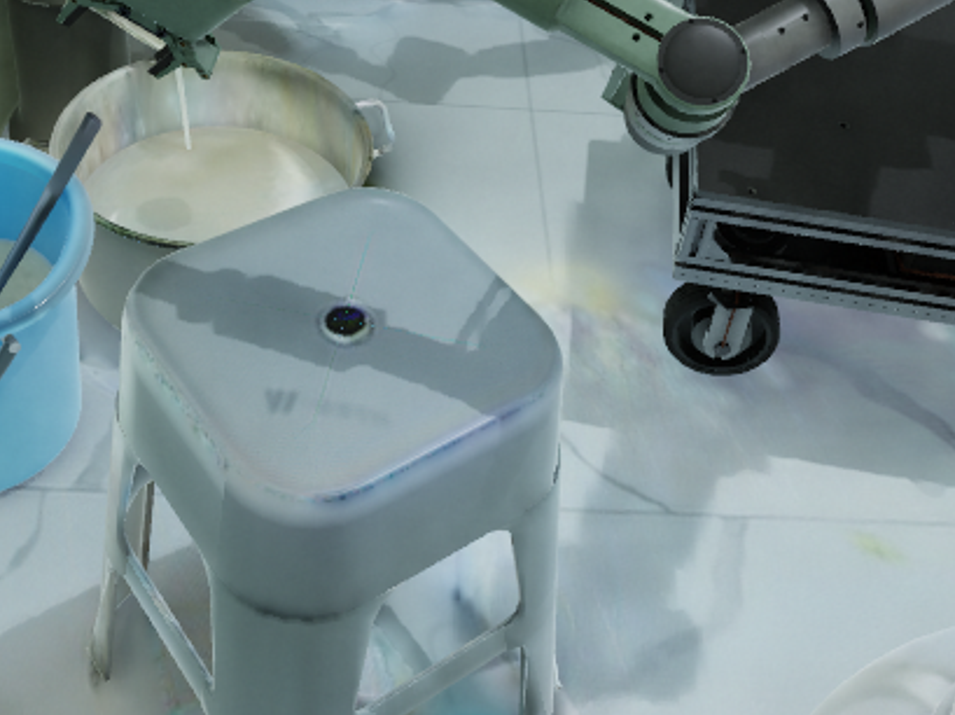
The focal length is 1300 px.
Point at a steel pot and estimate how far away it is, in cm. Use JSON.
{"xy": [251, 78], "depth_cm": 185.6}
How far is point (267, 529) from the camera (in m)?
0.919
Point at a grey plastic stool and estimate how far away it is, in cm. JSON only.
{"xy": [307, 365], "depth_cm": 99.1}
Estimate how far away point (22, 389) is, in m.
1.398
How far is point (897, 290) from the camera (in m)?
1.480
